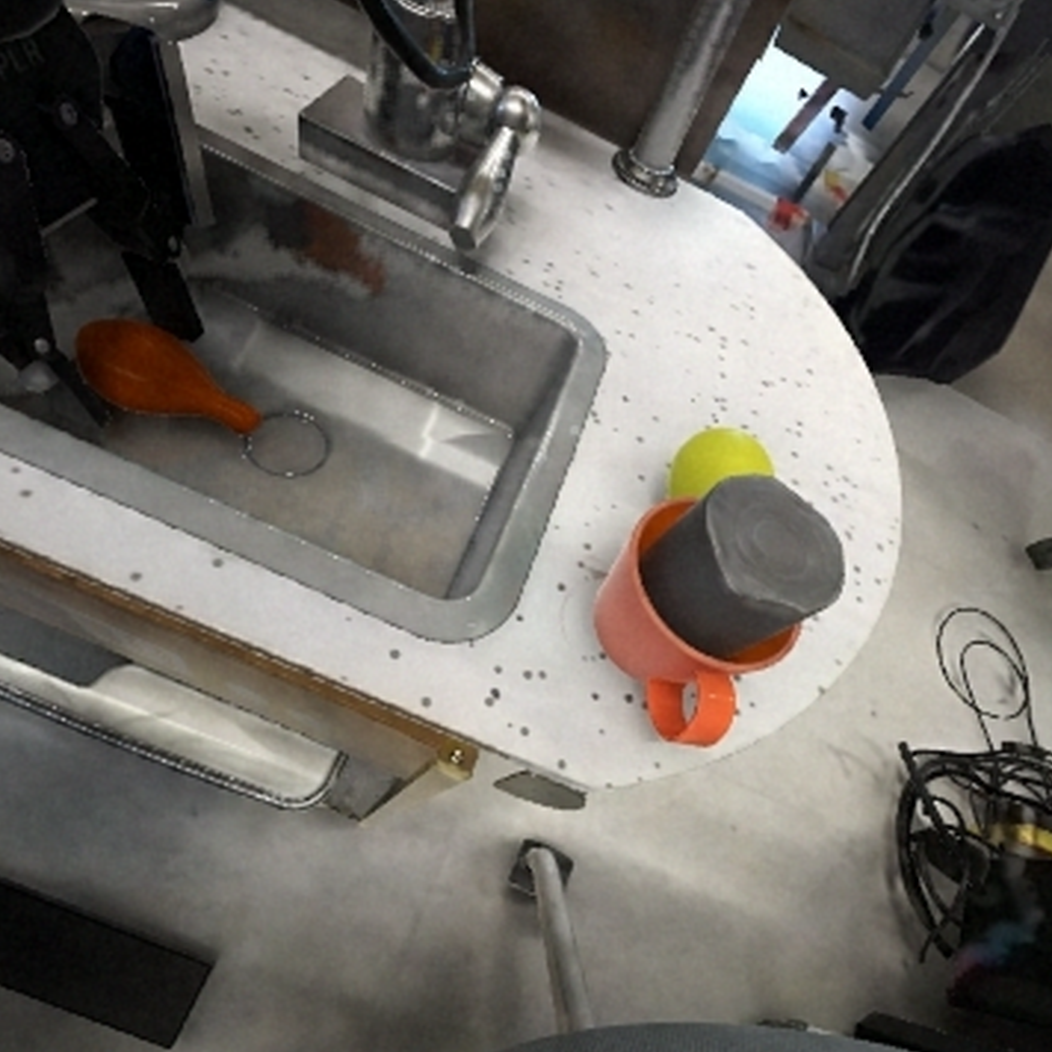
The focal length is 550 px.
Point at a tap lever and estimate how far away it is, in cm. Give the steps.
Position in the image: (506, 116)
Edge pixels: (488, 232), (505, 83)
Size in pixels = sqrt((505 - 488)^2 + (232 - 83)^2) = 150 px
Actual size ≈ 6.5 cm
Depth = focal length * actual size / size in pixels = 550 * 6.5 / 150 = 23.8 cm
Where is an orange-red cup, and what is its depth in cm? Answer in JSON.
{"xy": [648, 645], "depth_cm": 16.2}
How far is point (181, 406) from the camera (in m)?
0.247
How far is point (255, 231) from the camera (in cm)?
26.9
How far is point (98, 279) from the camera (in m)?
0.257
